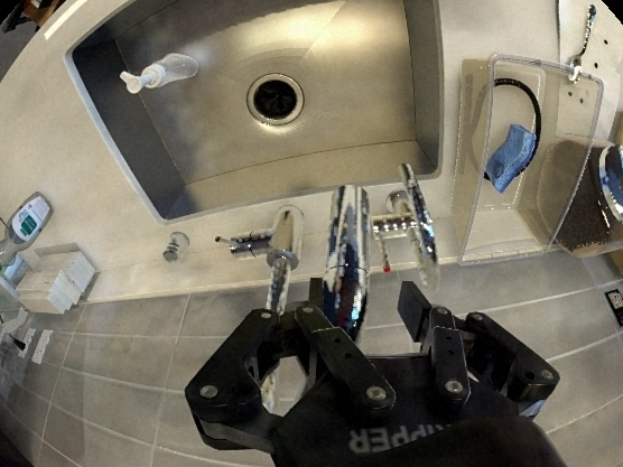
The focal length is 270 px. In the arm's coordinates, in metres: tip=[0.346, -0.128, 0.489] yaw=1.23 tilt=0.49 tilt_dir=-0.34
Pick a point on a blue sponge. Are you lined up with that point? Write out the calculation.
Blue sponge: at (513, 145)
Going straight down, the gripper lands at: (332, 98)
Gap right in the image: about 0.266 m
Gap up in the image: about 0.039 m, after correcting for the viewing angle (in raw pixels, the point is below the landing spot)
Image right, in the arm's axes = (cos(yaw), sin(yaw)) = (cos(1.23), sin(1.23)) = (0.334, 0.942)
Image up, in the arm's axes = (-sin(yaw), cos(yaw)) = (-0.942, 0.334)
Move = gap right * image right + gap up * image up = 0.266 * (0.334, 0.942) + 0.039 * (-0.942, 0.334) = (0.052, 0.264) m
Target = tip + move = (0.346, -0.128) + (0.052, 0.264) = (0.398, 0.136) m
Distance to move = sqrt(0.052^2 + 0.264^2) = 0.269 m
Lined up (within 0.02 m)? 0.269 >= 0.02, so no
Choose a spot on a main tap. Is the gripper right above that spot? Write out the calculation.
Main tap: at (270, 243)
Going straight down, the gripper lands at: (332, 98)
Gap right in the image: about -0.094 m
Gap up in the image: about -0.164 m
Image right, in the arm's axes = (cos(yaw), sin(yaw)) = (cos(1.23), sin(1.23)) = (0.334, 0.942)
Image up, in the arm's axes = (-sin(yaw), cos(yaw)) = (-0.942, 0.334)
Move = gap right * image right + gap up * image up = -0.094 * (0.334, 0.942) + (-0.164) * (-0.942, 0.334) = (0.123, -0.143) m
Target = tip + move = (0.346, -0.128) + (0.123, -0.143) = (0.469, -0.271) m
Distance to move = sqrt(0.123^2 + (-0.143)^2) = 0.189 m
Lined up (within 0.02 m)? 0.189 >= 0.02, so no
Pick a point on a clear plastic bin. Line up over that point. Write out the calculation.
Clear plastic bin: at (568, 123)
Going straight down, the gripper lands at: (332, 98)
Gap right in the image: about 0.338 m
Gap up in the image: about 0.113 m, after correcting for the viewing angle (in raw pixels, the point is below the landing spot)
Image right, in the arm's axes = (cos(yaw), sin(yaw)) = (cos(1.23), sin(1.23)) = (0.334, 0.942)
Image up, in the arm's axes = (-sin(yaw), cos(yaw)) = (-0.942, 0.334)
Move = gap right * image right + gap up * image up = 0.338 * (0.334, 0.942) + 0.113 * (-0.942, 0.334) = (0.006, 0.356) m
Target = tip + move = (0.346, -0.128) + (0.006, 0.356) = (0.352, 0.228) m
Distance to move = sqrt(0.006^2 + 0.356^2) = 0.356 m
Lined up before the move (within 0.02 m)? 0.356 >= 0.02, so no
